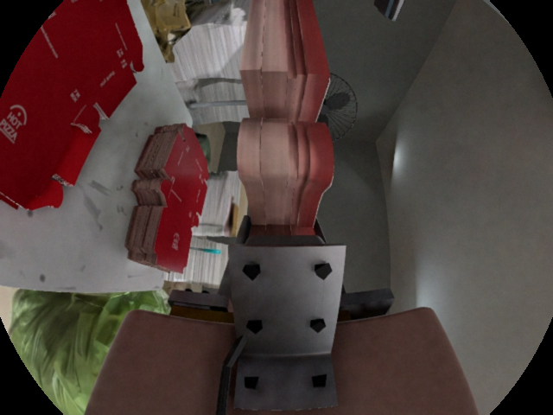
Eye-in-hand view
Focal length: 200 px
> Looking at this photo, what's the depth of the spot at column 146, row 199, in m? A rough figure will do. Use a full sentence.
The distance between the lens and the spot at column 146, row 199 is 0.41 m.
> dist the spot at column 210, row 72 to the spot at column 115, row 305, in m? A rough figure will do. Use a full sentence.
The estimated distance from the spot at column 115, row 305 to the spot at column 210, row 72 is 1.14 m.
> Along the viewing direction, how far away is the spot at column 210, row 72, in m? A rough figure will do. Use a full sentence.
The image puts the spot at column 210, row 72 at a depth of 0.89 m.
